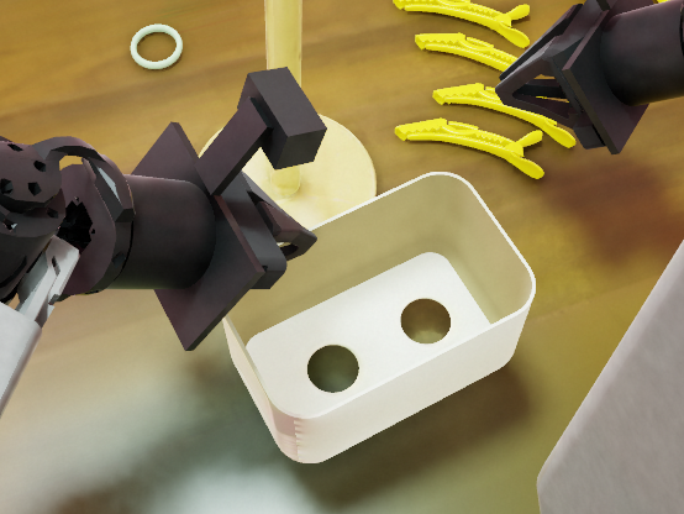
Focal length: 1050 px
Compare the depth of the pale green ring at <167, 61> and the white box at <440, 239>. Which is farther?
The pale green ring.
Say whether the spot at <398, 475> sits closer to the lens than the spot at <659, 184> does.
Yep.
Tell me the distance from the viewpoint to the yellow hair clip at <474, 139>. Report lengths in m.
0.800 m.
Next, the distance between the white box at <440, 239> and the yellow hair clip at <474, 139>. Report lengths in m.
0.129 m.
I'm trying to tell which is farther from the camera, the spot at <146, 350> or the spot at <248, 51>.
The spot at <248, 51>.
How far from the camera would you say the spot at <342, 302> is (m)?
0.690 m.
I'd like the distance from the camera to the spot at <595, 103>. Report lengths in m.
0.622 m.
